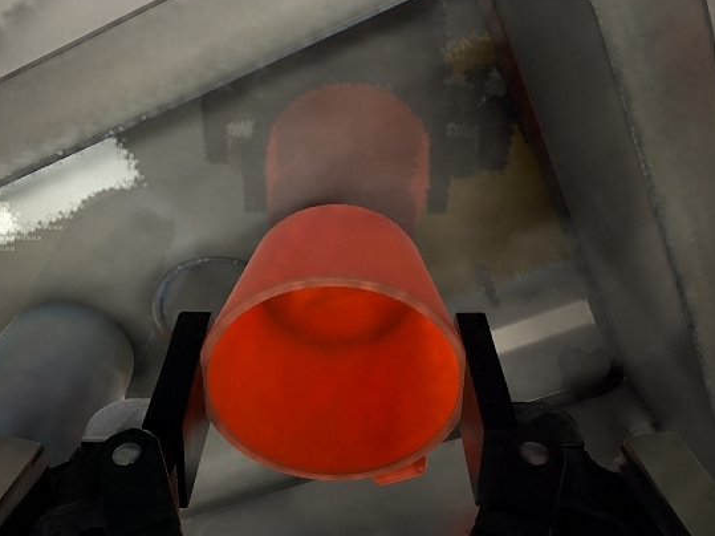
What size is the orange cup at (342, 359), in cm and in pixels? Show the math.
True size ≈ 6.1 cm
Edges: (279, 471), (411, 240)
Size in pixels = √((411 − 279)² + (471 − 240)²) = 266 px
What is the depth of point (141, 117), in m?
0.111
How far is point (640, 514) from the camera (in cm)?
11.3
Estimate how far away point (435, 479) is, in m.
0.224
